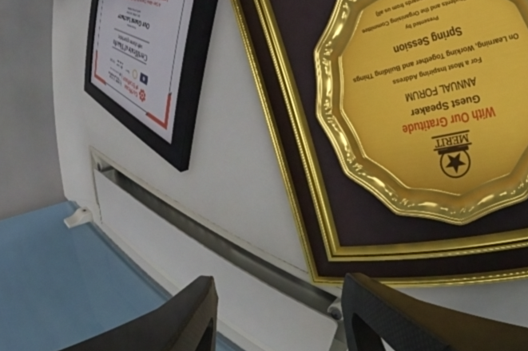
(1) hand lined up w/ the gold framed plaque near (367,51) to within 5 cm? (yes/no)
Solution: No.
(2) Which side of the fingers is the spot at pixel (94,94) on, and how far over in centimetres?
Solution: left by 23.5
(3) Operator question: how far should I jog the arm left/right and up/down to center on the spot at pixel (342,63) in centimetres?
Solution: right by 4.5 / up by 7.5
